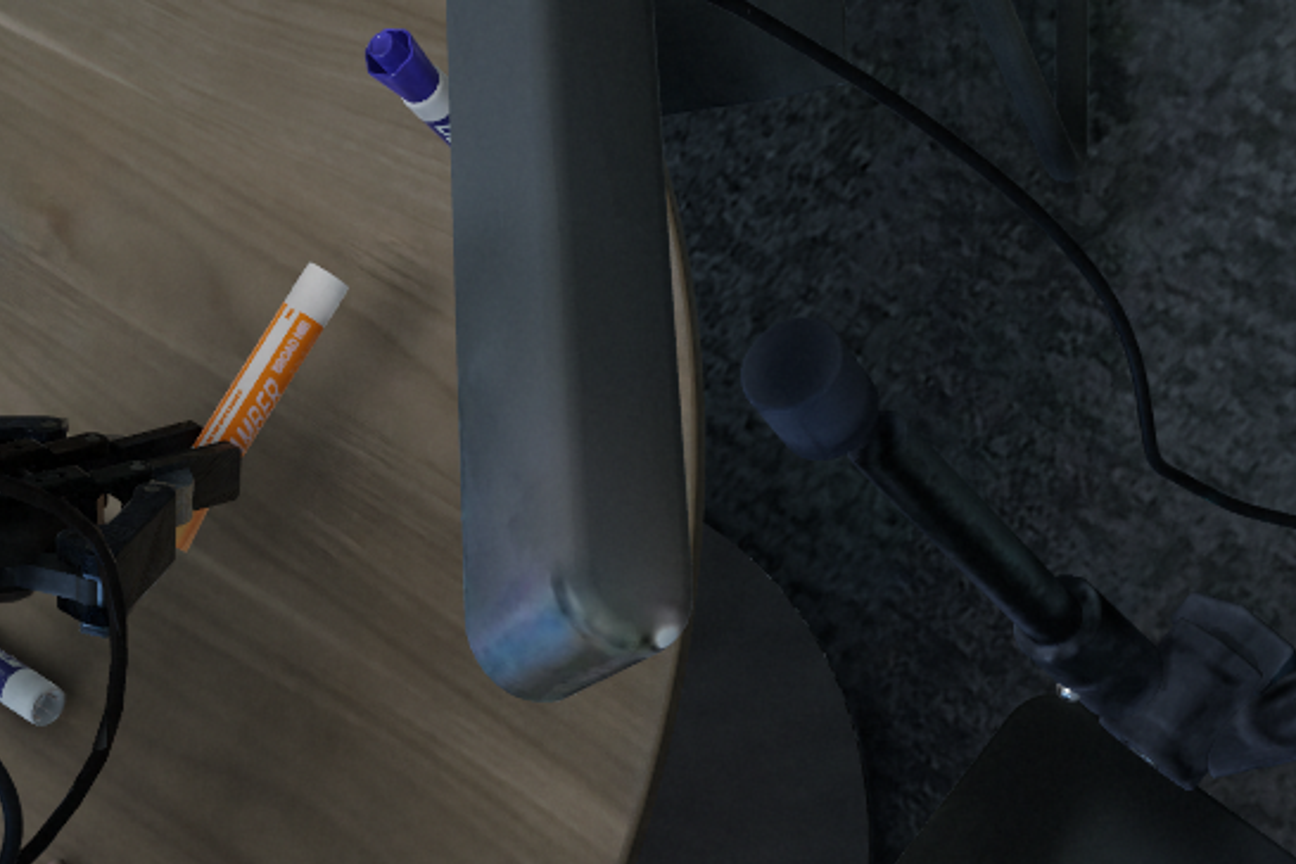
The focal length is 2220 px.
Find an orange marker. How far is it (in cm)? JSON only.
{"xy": [269, 361], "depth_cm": 80.9}
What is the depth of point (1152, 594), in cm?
145.8
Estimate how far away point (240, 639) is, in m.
0.858
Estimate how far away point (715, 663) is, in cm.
156.1
